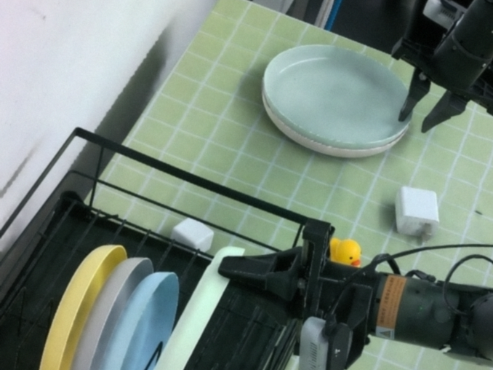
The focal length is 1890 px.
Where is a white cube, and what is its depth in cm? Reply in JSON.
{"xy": [420, 215], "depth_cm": 213.6}
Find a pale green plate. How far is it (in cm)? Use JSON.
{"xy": [303, 95], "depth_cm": 227.1}
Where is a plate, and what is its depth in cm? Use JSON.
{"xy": [277, 121], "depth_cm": 221.6}
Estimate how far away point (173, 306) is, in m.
1.84
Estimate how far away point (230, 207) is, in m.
2.12
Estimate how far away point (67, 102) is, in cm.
206.3
